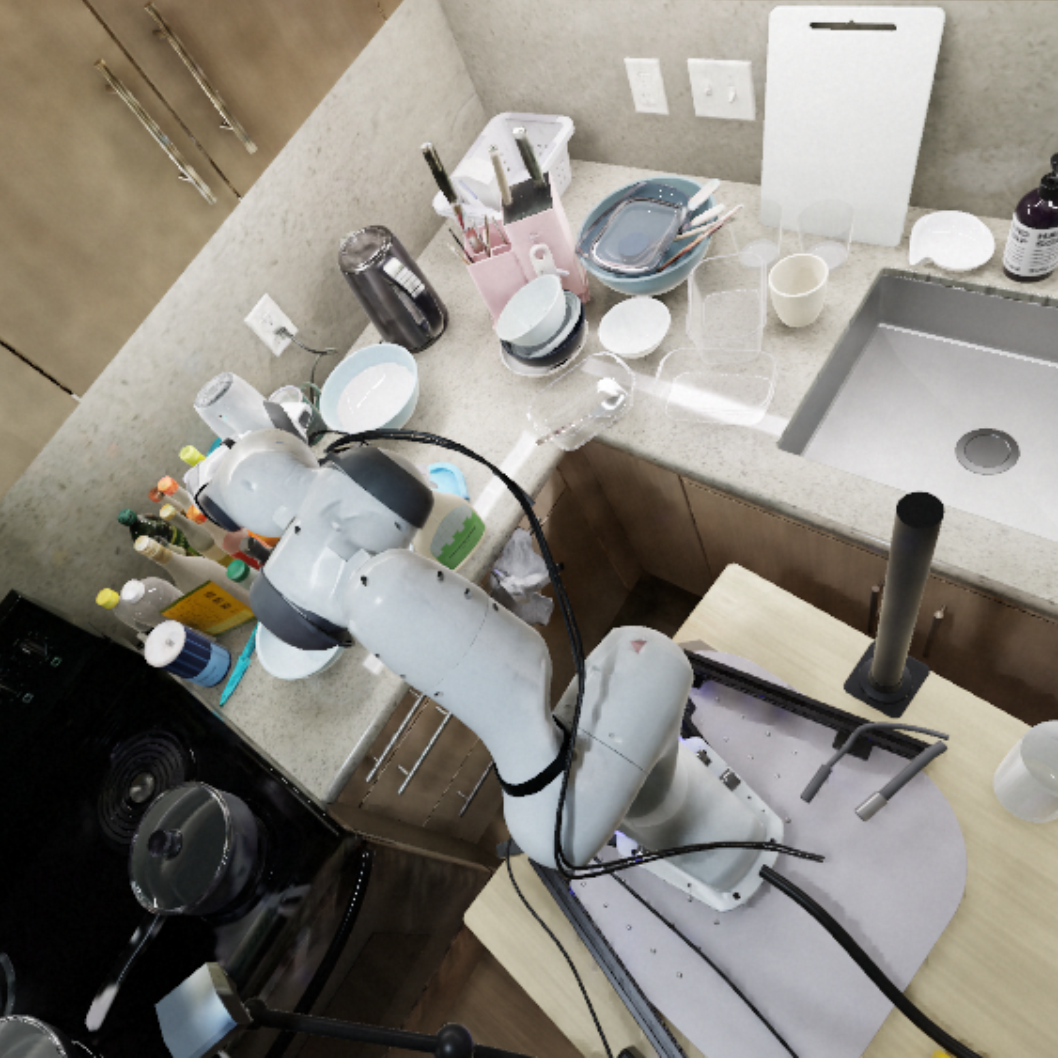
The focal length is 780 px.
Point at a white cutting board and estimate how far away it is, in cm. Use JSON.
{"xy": [846, 151], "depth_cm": 129.4}
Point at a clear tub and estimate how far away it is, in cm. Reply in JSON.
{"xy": [679, 397], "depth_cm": 138.7}
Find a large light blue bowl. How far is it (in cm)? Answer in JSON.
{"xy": [357, 359], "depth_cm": 163.3}
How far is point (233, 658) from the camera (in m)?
1.506
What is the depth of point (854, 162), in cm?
129.9
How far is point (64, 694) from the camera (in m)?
1.433
